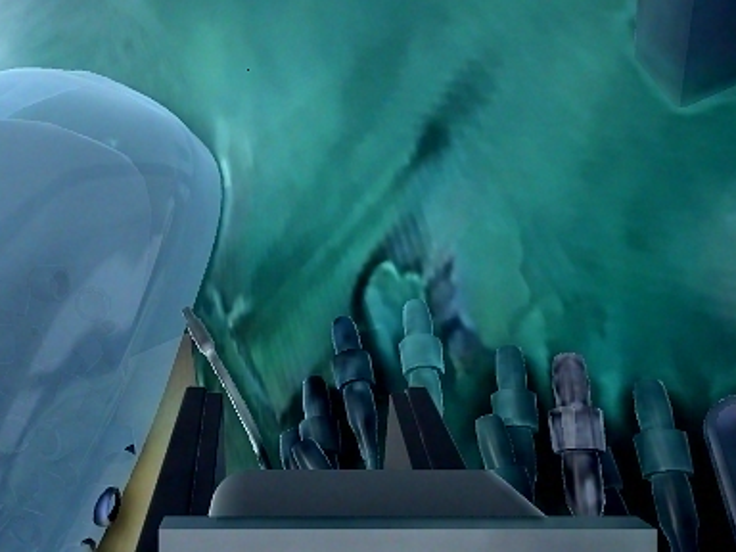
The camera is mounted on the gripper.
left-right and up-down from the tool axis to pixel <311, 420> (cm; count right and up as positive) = [0.8, -6.3]
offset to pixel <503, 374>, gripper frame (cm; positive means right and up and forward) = [7.2, -4.0, 8.7]
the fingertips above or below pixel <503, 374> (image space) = below
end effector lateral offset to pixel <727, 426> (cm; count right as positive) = 12.5
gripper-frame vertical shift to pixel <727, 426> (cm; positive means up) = -3.6
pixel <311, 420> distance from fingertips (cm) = 11.2
